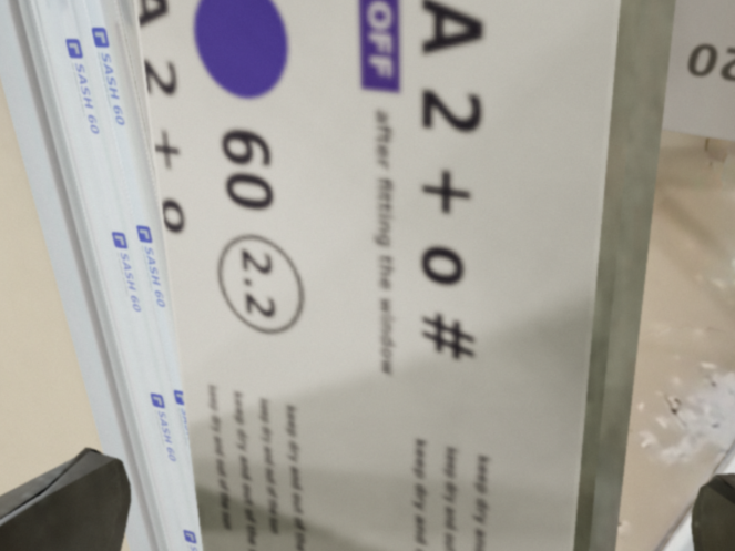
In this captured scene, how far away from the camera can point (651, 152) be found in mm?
105

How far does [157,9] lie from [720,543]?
0.100 m

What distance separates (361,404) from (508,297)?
2.6cm

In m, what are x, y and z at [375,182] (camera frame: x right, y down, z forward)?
(0.001, -0.010, 0.106)

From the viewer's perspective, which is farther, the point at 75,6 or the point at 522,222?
the point at 75,6

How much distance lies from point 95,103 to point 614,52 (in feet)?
4.563

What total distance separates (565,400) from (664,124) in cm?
20.3

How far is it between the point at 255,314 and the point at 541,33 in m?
0.050

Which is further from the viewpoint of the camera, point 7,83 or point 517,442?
point 7,83

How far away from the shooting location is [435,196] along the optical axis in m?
0.103

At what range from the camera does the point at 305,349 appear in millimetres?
120

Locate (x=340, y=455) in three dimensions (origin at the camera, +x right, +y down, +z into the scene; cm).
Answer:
(-0.3, 2.3, 12.4)

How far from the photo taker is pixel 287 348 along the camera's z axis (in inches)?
4.77

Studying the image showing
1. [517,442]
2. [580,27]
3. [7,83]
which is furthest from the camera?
[7,83]

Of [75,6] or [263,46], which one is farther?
[75,6]

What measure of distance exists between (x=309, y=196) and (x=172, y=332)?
146.5cm

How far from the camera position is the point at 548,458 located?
0.110 metres

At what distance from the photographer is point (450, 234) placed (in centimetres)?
10.4

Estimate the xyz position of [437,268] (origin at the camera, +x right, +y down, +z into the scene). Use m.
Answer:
(0.008, -0.001, 0.107)

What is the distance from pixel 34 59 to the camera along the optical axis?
1444mm

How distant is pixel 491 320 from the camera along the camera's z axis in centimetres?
10.6

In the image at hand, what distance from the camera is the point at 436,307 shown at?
0.357 feet

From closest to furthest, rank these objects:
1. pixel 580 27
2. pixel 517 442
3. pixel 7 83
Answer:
pixel 580 27 < pixel 517 442 < pixel 7 83
